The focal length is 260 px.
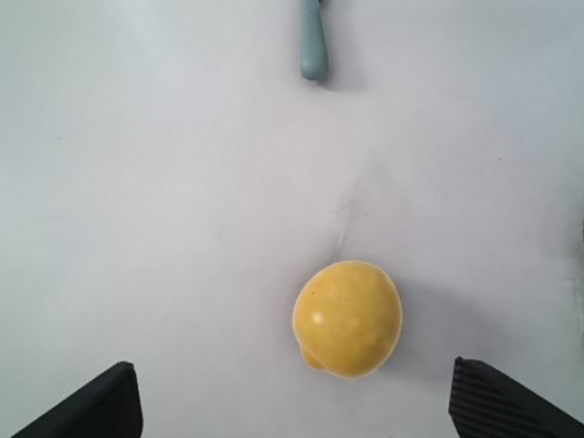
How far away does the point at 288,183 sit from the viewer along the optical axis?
0.658ft

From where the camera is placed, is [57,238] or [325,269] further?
[57,238]

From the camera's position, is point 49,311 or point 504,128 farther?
point 504,128

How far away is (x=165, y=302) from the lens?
0.175 meters

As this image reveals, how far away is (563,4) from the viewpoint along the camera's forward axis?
0.259 metres

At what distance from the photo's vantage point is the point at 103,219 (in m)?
0.189

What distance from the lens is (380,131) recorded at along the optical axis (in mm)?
215

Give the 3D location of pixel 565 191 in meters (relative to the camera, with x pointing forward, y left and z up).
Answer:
(0.205, -0.221, 0.022)

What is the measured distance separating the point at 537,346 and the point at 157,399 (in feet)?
0.835

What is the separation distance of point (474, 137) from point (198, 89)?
0.785 feet

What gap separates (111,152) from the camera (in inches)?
7.99

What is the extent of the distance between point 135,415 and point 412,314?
167 mm

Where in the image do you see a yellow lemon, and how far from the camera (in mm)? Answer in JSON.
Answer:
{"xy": [334, 332], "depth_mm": 121}

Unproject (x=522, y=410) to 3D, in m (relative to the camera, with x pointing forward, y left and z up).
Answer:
(0.052, -0.047, -0.039)

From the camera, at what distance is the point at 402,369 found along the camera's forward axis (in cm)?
16.9

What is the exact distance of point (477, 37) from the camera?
0.245 metres

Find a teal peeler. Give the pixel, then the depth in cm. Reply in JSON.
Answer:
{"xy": [316, 52], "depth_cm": 20.6}

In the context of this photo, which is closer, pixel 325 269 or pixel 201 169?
pixel 325 269

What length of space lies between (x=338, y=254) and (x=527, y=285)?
0.139m
